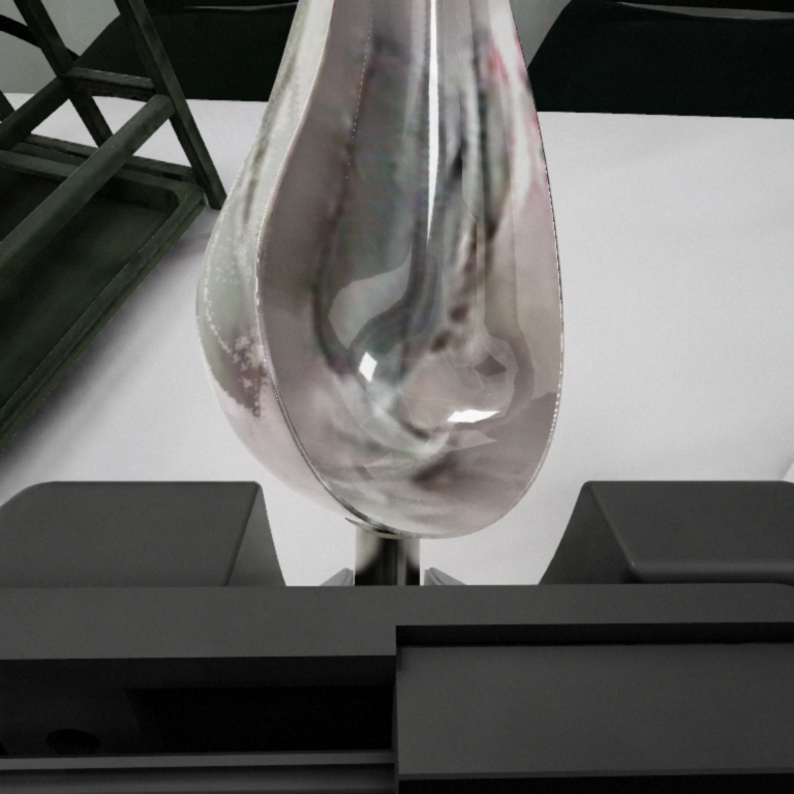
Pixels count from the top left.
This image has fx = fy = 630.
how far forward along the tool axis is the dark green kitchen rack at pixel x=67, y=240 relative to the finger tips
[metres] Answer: 0.303
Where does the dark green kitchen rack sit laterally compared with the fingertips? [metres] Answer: left: 0.205
